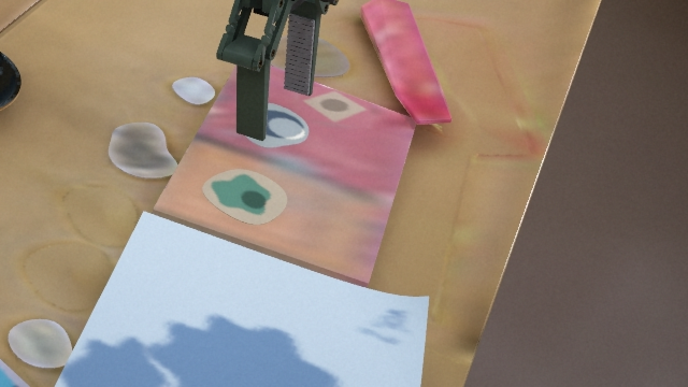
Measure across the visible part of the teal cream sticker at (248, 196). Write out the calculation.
True span ≈ 5.9 cm
Edge pixels: (210, 177), (280, 212)
Span in pixels = √((280 - 210)² + (212 - 177)²) = 78 px
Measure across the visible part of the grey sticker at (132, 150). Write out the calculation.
True span ≈ 4.6 cm
Edge pixels: (108, 150), (167, 150)
Span in pixels = 167 - 108 = 59 px
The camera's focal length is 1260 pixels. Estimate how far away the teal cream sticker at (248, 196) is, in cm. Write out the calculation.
Distance = focal length × true span / span in pixels = 1260 × 5.9 / 78 = 95.3 cm
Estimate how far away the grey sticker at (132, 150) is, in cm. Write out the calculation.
Distance = focal length × true span / span in pixels = 1260 × 4.6 / 59 = 98.2 cm
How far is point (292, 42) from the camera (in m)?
1.002
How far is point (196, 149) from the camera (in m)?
0.960
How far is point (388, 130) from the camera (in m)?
1.059
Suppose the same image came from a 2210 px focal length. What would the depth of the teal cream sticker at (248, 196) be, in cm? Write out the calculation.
Distance = focal length × true span / span in pixels = 2210 × 5.9 / 78 = 167.2 cm
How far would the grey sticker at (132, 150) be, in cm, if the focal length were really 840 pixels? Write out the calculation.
Distance = focal length × true span / span in pixels = 840 × 4.6 / 59 = 65.5 cm
